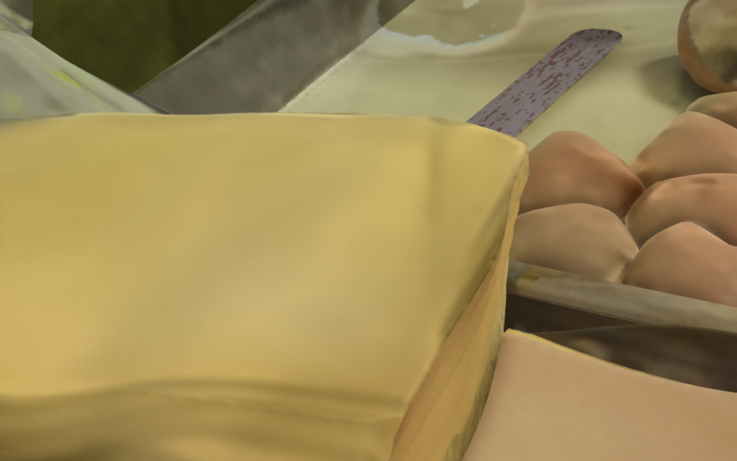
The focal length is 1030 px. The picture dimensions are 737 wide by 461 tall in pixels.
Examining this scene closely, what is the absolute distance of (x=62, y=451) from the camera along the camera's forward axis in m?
0.109

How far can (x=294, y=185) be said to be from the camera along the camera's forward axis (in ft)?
0.515

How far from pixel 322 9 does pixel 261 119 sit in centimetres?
20.9

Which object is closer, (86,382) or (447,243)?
(86,382)

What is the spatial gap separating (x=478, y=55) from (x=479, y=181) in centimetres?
23.5

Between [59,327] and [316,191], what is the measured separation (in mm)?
48

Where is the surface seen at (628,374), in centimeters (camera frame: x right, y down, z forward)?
(4.3, 2.4, 17.1)

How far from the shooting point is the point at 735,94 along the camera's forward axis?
28.2 cm

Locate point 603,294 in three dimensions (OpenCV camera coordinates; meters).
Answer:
(0.046, 0.013, 0.201)

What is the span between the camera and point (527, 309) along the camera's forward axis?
0.225 m

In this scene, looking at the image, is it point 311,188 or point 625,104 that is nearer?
point 311,188

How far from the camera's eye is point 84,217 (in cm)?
14.8

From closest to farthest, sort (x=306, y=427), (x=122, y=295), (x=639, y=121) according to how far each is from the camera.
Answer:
(x=306, y=427) < (x=122, y=295) < (x=639, y=121)

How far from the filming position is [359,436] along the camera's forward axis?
0.103 m

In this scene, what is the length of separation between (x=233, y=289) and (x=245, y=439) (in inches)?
1.10

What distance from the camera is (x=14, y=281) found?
0.433 ft

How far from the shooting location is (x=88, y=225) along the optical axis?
146mm
